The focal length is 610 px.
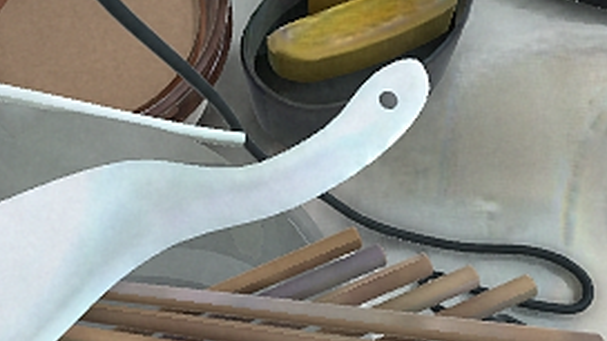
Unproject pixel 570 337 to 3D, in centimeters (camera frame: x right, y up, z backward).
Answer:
(7.7, -4.9, -17.6)

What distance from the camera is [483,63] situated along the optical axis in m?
0.400

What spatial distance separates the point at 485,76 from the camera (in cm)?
39.6

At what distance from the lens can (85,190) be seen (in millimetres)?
205

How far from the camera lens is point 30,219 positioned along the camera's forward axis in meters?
0.200

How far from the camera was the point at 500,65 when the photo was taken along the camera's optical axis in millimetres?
399

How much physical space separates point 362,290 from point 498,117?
0.225 metres

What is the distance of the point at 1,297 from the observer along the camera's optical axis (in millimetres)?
186

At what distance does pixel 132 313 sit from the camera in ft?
0.610

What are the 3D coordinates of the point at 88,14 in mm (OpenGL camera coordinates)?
(-122, 86, -349)

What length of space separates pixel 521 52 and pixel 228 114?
0.730 ft

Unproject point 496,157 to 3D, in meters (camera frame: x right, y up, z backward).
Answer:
(0.114, 0.006, -0.373)

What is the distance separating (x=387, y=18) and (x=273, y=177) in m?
0.169

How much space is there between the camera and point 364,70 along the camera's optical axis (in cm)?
36.1

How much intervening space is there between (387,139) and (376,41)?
0.133 metres

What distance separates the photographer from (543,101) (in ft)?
1.273
